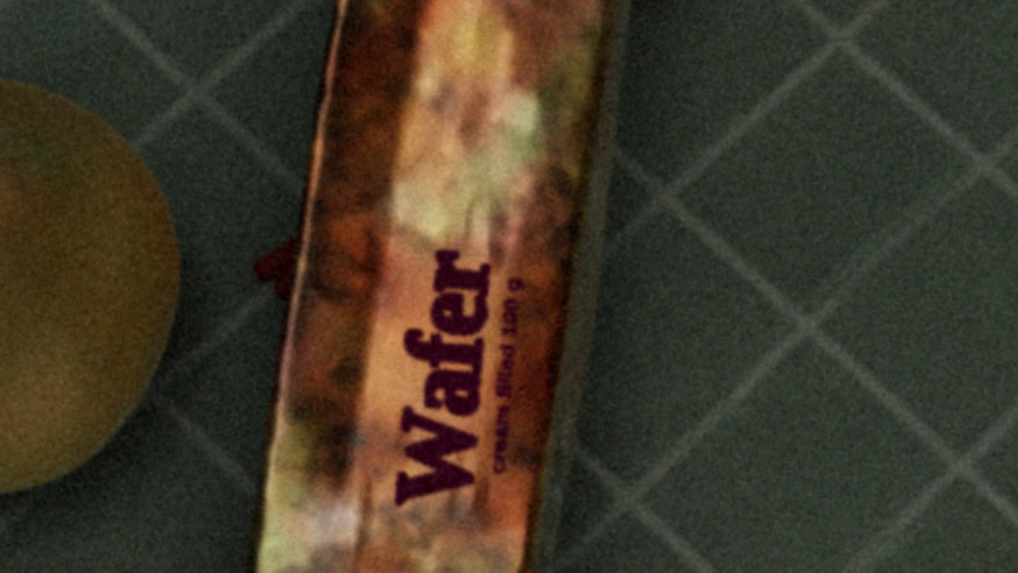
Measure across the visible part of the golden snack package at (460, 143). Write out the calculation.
Physical span ≈ 5.6 cm
Edges: (312, 120), (612, 167)
Apparent span = √((612 − 312)² + (167 − 120)²) = 304 px
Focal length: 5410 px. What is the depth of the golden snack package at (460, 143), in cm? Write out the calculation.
Depth = focal length × physical span ÷ apparent span = 5410 × 5.6 ÷ 304 = 99.7 cm
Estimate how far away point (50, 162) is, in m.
0.930
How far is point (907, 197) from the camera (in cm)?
100.4
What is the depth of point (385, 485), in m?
0.925
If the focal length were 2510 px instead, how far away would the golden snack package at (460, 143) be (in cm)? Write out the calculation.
Depth = focal length × physical span ÷ apparent span = 2510 × 5.6 ÷ 304 = 46.2 cm
